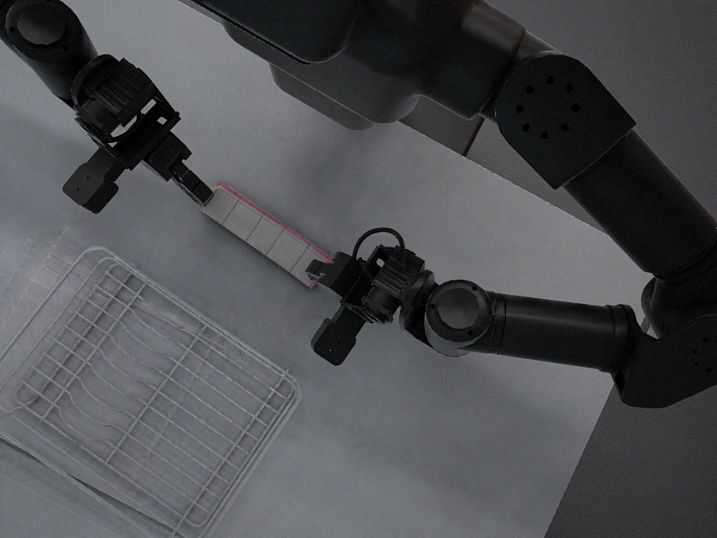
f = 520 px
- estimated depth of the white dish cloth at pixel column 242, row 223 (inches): 35.1
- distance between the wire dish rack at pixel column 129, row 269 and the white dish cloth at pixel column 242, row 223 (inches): 7.7
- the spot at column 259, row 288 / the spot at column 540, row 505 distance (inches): 24.2
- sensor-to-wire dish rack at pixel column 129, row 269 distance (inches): 33.1
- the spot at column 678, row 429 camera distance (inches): 66.4
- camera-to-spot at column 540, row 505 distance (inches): 35.5
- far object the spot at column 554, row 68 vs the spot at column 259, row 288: spot at column 259, row 288
